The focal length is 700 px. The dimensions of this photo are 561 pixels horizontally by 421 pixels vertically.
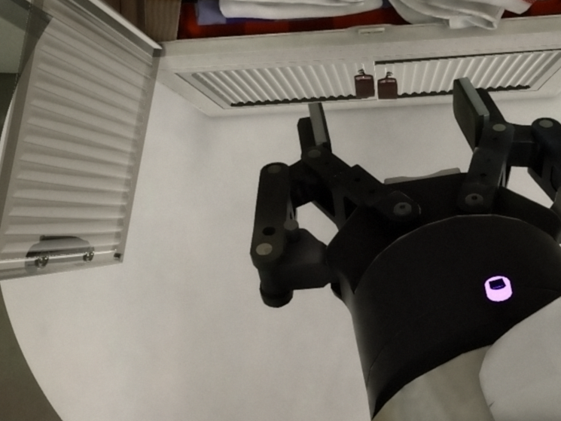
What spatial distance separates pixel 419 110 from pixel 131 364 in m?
0.506

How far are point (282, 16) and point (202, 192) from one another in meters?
0.382

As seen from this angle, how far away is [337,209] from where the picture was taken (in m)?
0.278

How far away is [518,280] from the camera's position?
0.185 meters

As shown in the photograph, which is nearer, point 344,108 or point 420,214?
point 420,214

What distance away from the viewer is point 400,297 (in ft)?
0.648

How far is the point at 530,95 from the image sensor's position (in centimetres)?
85.6

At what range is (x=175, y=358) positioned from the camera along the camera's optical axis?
940 mm

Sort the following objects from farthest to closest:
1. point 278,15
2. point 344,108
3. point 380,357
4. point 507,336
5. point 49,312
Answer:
point 49,312
point 344,108
point 278,15
point 380,357
point 507,336

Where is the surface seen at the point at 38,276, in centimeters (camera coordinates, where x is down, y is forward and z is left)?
(8.8, 97.4, 32.4)

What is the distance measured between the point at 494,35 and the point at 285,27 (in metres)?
0.189

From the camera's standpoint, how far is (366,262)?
23.5cm

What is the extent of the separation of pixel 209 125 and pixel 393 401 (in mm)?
795

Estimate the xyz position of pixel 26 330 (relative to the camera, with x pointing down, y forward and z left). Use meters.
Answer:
(0.160, 0.974, 0.339)

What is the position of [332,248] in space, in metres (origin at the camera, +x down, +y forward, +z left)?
(0.013, 0.243, -0.018)

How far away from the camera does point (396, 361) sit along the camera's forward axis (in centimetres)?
18.7

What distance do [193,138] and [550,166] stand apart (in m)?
0.716

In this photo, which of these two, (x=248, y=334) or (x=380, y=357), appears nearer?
(x=380, y=357)

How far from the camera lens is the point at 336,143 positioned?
91.4 cm

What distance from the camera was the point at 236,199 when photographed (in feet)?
3.064

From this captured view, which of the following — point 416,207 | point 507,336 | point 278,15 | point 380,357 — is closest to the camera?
point 507,336

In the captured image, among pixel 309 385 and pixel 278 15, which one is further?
pixel 309 385

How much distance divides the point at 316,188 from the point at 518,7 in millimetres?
378
